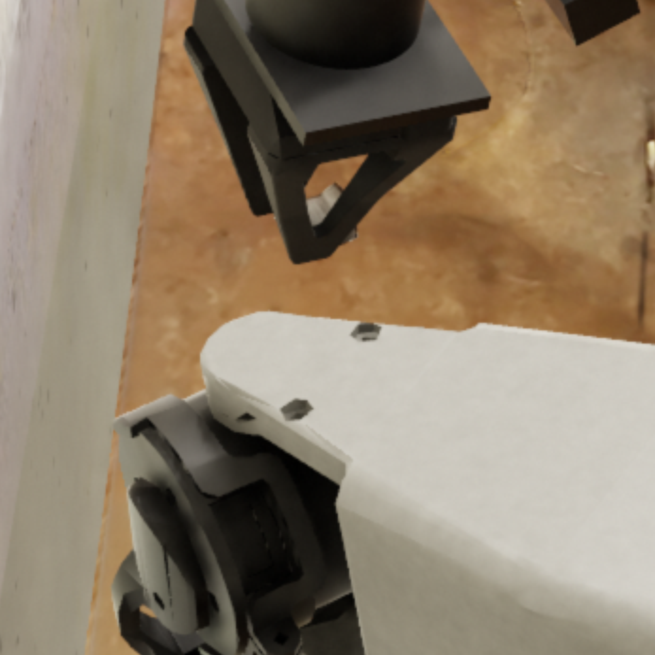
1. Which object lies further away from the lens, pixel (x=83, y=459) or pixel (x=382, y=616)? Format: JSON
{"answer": "pixel (x=83, y=459)"}
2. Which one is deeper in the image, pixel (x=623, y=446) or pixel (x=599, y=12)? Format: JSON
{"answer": "pixel (x=599, y=12)"}
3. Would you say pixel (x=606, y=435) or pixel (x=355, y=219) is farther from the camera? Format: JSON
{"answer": "pixel (x=355, y=219)"}
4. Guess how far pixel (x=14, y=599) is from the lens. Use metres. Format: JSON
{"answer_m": 1.61}
